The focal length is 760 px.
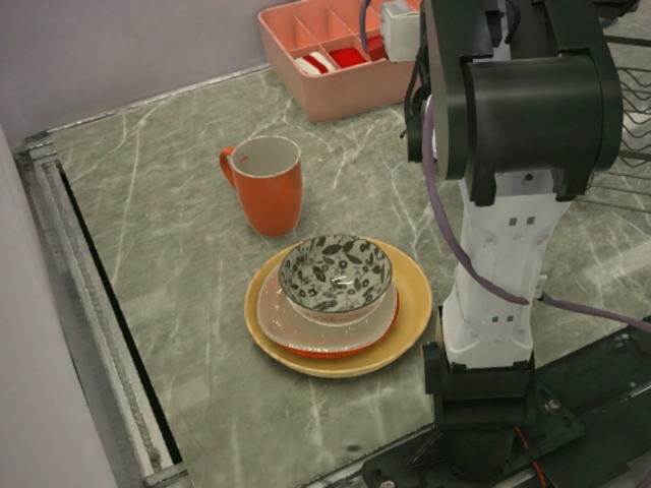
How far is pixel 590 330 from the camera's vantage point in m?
0.798

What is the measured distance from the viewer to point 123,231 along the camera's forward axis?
0.964 meters

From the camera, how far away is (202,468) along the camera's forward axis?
27.85 inches

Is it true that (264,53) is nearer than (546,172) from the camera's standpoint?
No

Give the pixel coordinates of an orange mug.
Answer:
(262, 163)

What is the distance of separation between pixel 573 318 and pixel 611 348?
5.2 cm

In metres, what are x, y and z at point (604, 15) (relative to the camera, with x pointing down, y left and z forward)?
(-0.257, -0.315, 0.862)

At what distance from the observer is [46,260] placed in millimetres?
982

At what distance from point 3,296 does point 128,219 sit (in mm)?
887

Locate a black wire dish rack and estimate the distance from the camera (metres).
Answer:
(622, 154), 0.833 metres

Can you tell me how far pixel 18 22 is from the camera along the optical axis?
1.053m

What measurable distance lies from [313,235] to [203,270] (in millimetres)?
140

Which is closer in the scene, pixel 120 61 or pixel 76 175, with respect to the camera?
pixel 76 175

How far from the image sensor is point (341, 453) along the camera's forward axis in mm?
709

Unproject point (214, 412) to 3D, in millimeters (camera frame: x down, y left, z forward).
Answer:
(166, 110, 753)

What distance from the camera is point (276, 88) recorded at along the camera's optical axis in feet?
3.916

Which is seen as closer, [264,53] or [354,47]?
[354,47]

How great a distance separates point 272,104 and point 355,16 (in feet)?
0.788

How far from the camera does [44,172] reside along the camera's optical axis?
3.630ft
